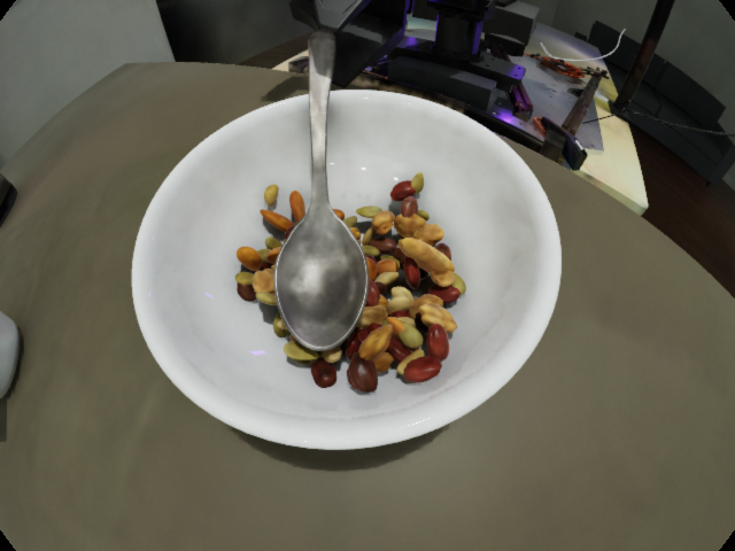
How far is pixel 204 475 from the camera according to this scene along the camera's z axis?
0.114 metres

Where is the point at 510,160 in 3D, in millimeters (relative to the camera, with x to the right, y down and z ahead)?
(61, -49, 116)

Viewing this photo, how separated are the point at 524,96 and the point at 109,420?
22.14 inches

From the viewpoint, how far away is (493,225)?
0.439ft

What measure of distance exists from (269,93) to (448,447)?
36.3 cm

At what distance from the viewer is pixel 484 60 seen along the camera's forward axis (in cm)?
32.9

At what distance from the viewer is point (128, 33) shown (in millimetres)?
792

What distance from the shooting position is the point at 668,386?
0.410 ft

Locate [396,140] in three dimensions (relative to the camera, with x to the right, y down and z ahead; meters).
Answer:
(0.016, -0.075, 0.159)

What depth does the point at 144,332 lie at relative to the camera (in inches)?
3.02

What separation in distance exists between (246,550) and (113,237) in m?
0.243

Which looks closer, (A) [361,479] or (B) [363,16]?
(A) [361,479]

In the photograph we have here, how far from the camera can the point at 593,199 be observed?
20.7 cm

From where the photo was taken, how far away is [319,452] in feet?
0.405

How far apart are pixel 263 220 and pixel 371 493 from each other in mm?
150

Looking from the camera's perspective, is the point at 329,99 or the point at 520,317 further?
the point at 329,99

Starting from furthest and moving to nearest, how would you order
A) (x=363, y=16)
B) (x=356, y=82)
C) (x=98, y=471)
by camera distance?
(x=356, y=82) > (x=363, y=16) > (x=98, y=471)

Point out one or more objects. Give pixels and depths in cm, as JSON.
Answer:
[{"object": "spoon", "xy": [326, 296], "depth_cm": 13.3}]
